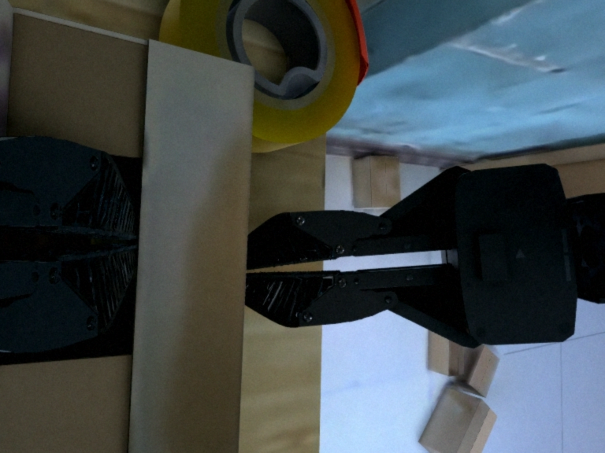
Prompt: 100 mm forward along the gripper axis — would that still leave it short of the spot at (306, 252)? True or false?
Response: false

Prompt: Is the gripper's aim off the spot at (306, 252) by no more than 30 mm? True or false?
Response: false

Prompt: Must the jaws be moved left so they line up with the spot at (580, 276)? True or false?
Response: false

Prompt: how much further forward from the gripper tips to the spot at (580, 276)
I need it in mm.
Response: 31

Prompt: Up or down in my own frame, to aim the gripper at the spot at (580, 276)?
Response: down

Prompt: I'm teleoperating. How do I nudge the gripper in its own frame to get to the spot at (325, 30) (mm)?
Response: 77 to the right, 147 up and 132 forward

